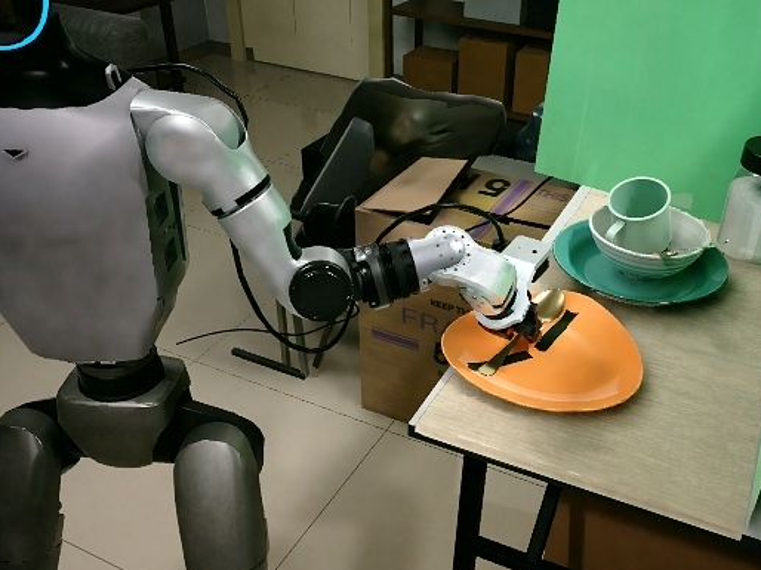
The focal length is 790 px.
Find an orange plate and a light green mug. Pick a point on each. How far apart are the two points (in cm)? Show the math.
Orange plate: pixel (561, 370), depth ≈ 94.5 cm
Light green mug: pixel (631, 205), depth ≈ 116.0 cm
Difference across the image ≈ 26.0 cm
Depth difference = 116.0 - 94.5 = 21.5 cm
Straight-line distance = √(difference across the image² + depth difference²) = √(26.0² + 21.5²) = 33.7 cm
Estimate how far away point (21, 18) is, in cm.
65.4
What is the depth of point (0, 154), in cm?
70.7
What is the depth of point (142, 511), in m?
1.704
